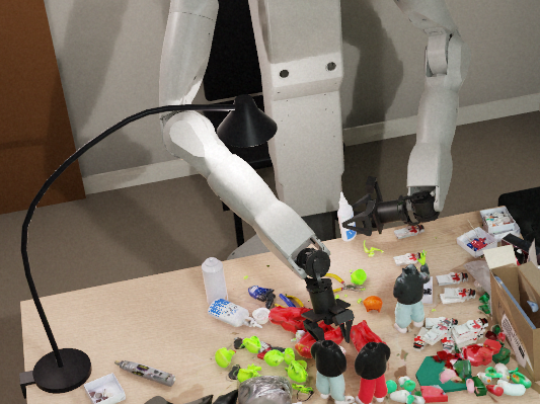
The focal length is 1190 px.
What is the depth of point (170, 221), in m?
4.58
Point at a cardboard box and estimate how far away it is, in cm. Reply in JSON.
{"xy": [536, 303], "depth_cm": 280.8}
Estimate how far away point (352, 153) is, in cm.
487.5
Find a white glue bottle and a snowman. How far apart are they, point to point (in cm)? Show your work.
White glue bottle: pixel (349, 236), depth ≈ 314.9 cm
Snowman: pixel (464, 327), depth ≈ 287.0 cm
Offset in the image plane ≈ 34.3 cm
Depth offset = 314.9 - 287.0 = 27.9 cm
Total distance = √(offset in the image plane² + depth offset²) = √(34.3² + 27.9²) = 44.2 cm
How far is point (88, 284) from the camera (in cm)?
430.7
